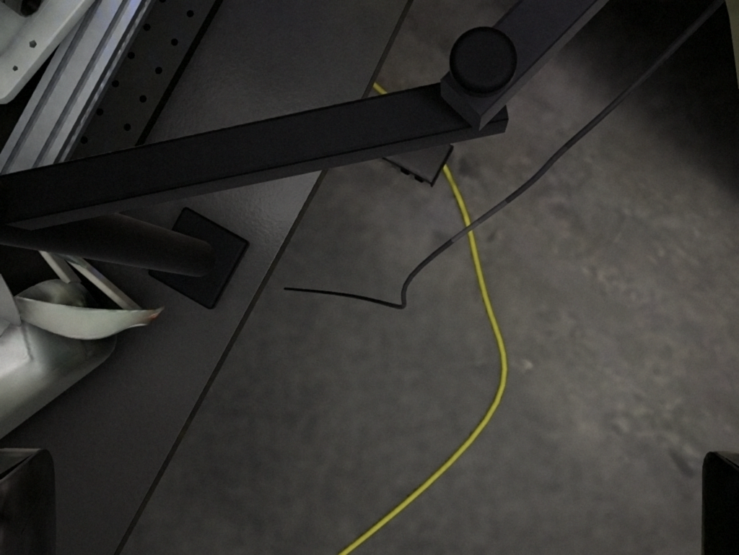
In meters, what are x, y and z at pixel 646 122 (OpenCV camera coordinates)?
(0.464, -0.259, 1.422)

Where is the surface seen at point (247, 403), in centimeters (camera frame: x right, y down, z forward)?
(-20.9, 21.6, 145.8)

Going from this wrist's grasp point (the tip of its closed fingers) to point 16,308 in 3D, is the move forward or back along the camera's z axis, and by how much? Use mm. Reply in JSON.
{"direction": "forward", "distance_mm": 419}

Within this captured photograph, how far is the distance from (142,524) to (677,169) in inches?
42.87

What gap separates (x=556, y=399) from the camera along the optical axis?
1.41 metres

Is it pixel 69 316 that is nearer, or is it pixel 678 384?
pixel 69 316

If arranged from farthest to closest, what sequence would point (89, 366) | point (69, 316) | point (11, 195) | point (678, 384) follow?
point (678, 384) → point (89, 366) → point (69, 316) → point (11, 195)

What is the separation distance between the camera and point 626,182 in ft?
4.66

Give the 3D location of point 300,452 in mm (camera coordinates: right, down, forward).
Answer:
(-117, 297, 1446)

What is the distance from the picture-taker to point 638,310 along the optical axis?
1408 millimetres

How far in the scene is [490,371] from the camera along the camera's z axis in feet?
4.67

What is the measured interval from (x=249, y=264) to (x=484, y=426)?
853mm

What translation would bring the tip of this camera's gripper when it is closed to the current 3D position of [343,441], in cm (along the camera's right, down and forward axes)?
(-4.5, 24.6, 131.6)

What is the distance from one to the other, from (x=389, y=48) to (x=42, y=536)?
598 millimetres

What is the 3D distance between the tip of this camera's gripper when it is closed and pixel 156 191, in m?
0.23

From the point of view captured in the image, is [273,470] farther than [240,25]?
Yes

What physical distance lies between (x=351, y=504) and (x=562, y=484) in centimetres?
35.3

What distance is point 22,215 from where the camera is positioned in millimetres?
337

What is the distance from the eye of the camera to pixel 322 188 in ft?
4.81

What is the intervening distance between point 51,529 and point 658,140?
1433 millimetres

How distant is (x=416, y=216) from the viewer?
4.751ft

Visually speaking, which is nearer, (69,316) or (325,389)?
(69,316)

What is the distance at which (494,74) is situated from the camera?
0.27 meters

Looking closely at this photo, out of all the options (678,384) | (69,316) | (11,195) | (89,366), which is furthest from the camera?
(678,384)

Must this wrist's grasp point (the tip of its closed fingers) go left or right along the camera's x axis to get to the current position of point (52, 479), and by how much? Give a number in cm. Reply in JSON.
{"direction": "left", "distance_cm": 4.2}

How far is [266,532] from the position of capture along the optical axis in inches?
56.86

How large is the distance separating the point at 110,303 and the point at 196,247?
112 mm
